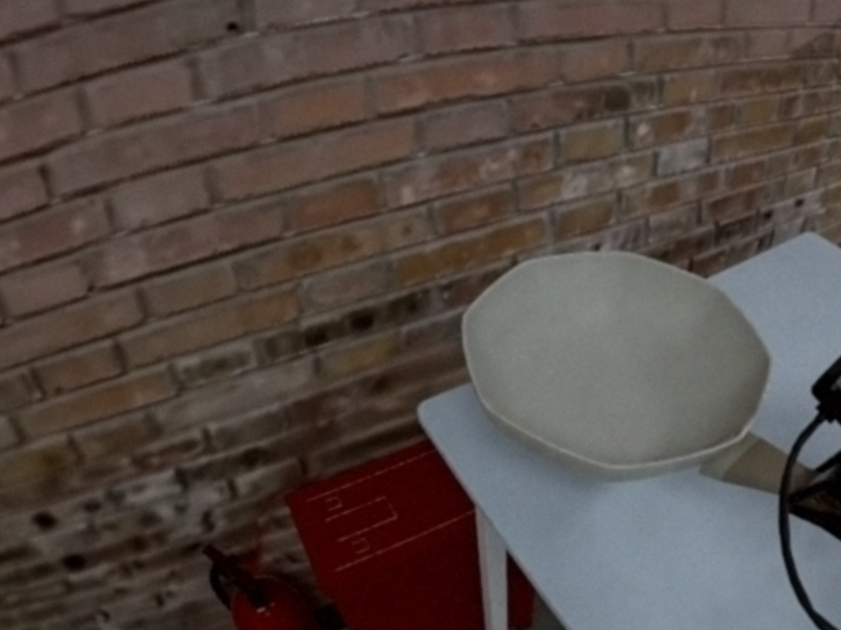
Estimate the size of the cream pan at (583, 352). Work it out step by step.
True size ≈ 30.4 cm
Opposite edges: (464, 356), (770, 378)
Apparent size = √((770 - 464)² + (378 - 356)²) = 307 px
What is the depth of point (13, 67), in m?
0.425
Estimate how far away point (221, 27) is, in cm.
52.2
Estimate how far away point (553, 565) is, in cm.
54.1
